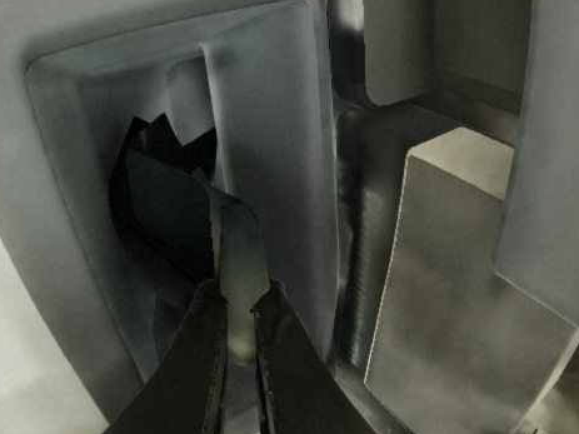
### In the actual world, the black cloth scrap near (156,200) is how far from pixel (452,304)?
7.1 cm

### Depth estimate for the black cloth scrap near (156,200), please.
10.4 cm

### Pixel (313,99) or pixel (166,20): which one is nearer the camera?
pixel (166,20)

